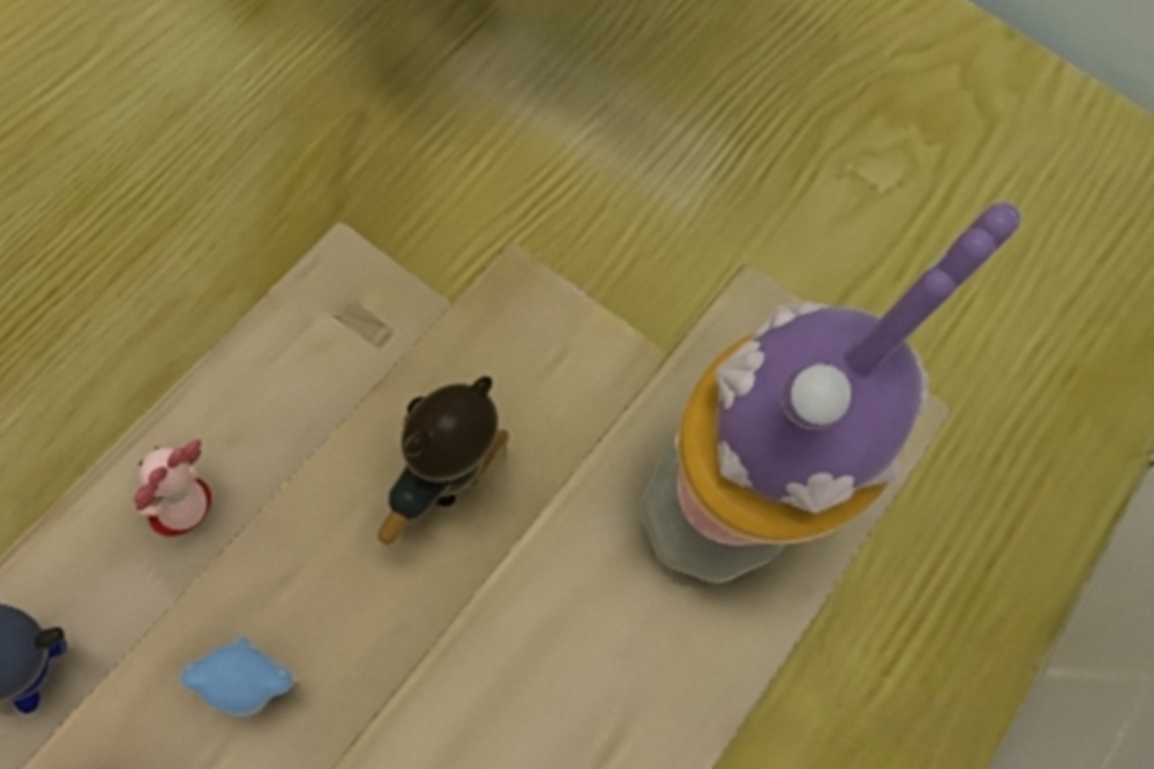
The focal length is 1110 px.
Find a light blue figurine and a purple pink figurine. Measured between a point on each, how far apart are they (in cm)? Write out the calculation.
Light blue figurine: at (247, 672), depth ≈ 25.9 cm
Purple pink figurine: at (776, 420), depth ≈ 17.8 cm
Difference in the image plane ≈ 11.6 cm
Depth difference = 25.9 - 17.8 = 8.1 cm
Straight-line distance = √(difference in the image plane² + depth difference²) = √(11.6² + 8.1²) = 14.1 cm
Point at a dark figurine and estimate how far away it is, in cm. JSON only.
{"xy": [436, 424], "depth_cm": 25.6}
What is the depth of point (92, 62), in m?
0.47
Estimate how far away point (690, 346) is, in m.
0.26
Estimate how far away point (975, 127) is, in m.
0.51
